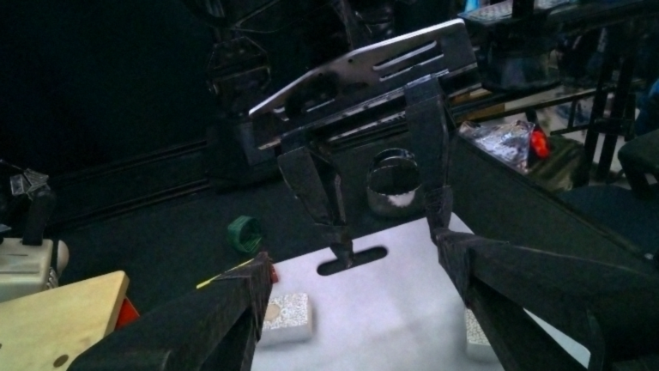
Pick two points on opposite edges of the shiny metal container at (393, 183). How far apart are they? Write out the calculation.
Physical span ≈ 8.5 cm
Edge pixels: (389, 149), (398, 217)
Span in pixels = √((398 - 389)² + (217 - 149)²) = 69 px
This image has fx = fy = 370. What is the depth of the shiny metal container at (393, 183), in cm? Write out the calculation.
Distance = focal length × physical span / span in pixels = 370 × 8.5 / 69 = 45.6 cm
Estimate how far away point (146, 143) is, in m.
0.78
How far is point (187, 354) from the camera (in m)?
0.08
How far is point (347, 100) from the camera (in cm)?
23.5
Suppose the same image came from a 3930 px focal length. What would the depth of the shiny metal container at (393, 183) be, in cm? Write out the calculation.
Distance = focal length × physical span / span in pixels = 3930 × 8.5 / 69 = 484.1 cm
